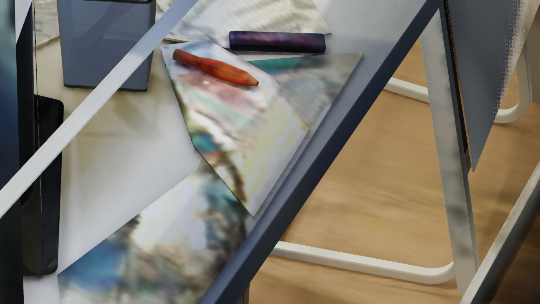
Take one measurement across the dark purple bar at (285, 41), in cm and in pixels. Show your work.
Real size ~ 8.3 cm
Endpoints: (229, 40), (325, 43)
Size in pixels = sqrt((325 - 229)**2 + (43 - 40)**2) = 96 px
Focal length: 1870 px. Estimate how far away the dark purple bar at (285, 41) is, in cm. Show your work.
Distance from the camera = focal length * real size / size in pixels = 1870 * 8.3 / 96 = 161.7 cm
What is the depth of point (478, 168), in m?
2.667
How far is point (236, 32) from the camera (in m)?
1.598
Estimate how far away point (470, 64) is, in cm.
231.1
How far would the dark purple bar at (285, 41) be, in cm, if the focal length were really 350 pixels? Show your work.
Distance from the camera = focal length * real size / size in pixels = 350 * 8.3 / 96 = 30.3 cm
